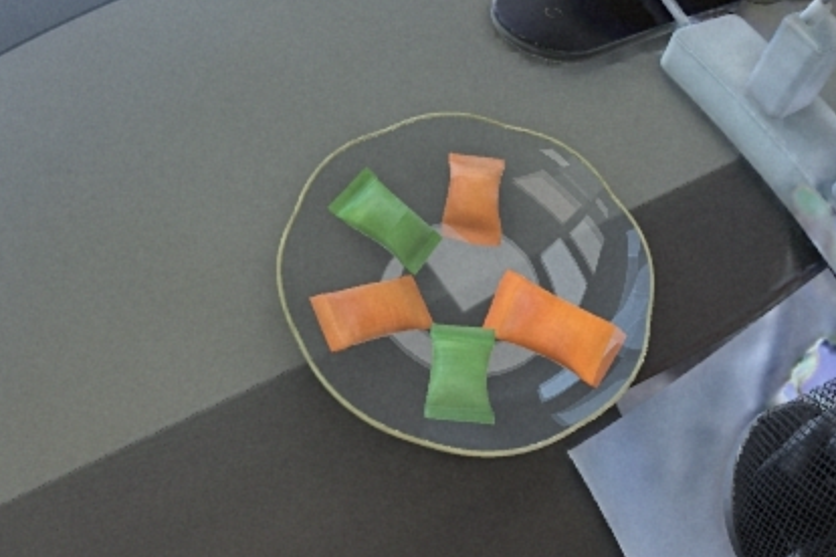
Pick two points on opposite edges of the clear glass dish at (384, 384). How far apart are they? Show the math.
Actual size ≈ 15.5 cm
Edges: (282, 232), (647, 337)
Apparent size = √((647 - 282)² + (337 - 232)²) = 380 px
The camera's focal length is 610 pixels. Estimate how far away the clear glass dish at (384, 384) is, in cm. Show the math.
Distance = focal length × actual size / apparent size = 610 × 15.5 / 380 = 24.9 cm
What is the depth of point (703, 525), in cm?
21.5
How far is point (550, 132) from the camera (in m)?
0.293
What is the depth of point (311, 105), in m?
0.302
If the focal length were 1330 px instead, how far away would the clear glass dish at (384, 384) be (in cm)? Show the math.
Distance = focal length × actual size / apparent size = 1330 × 15.5 / 380 = 54.2 cm
